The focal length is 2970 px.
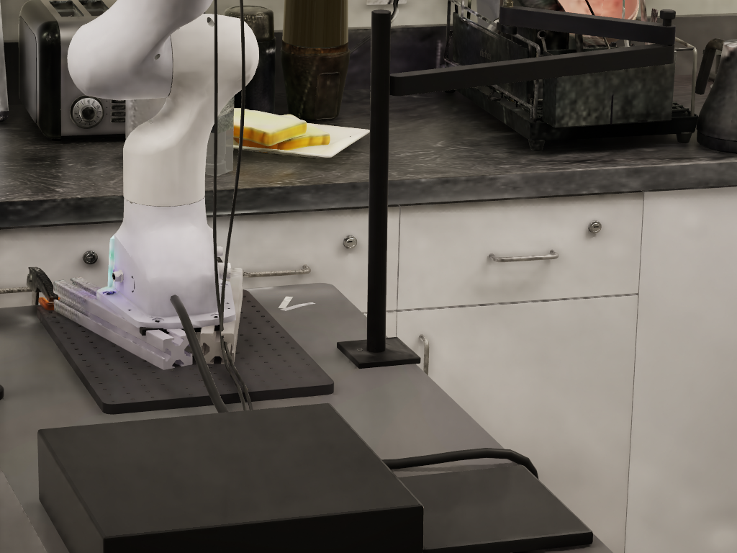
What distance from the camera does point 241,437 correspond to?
3410 mm

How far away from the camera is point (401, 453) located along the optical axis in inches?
142.78

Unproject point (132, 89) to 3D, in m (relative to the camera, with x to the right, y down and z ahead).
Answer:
(-0.312, -0.247, 3.923)

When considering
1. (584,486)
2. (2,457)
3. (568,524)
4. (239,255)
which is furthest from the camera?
(584,486)

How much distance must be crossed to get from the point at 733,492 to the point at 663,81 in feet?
2.249

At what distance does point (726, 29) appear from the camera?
5.210 metres

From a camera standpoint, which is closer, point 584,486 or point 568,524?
point 568,524

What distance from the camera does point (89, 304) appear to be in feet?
13.251

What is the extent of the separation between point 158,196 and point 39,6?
82.2cm

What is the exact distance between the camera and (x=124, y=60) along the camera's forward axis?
12.765 ft

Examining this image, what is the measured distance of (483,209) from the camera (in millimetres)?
4522

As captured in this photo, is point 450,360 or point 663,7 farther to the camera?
point 663,7

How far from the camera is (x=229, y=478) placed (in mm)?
3279

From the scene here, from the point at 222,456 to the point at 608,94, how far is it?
145.1 cm

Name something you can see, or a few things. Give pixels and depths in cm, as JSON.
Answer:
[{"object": "white plate", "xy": [345, 135], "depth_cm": 466.2}, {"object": "dark brown container", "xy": [309, 80], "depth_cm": 476.9}]

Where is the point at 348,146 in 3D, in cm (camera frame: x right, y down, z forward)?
(-3.1, -20.3, 464.5)

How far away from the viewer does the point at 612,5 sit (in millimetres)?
4916

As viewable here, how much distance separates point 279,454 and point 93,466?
21.1 cm
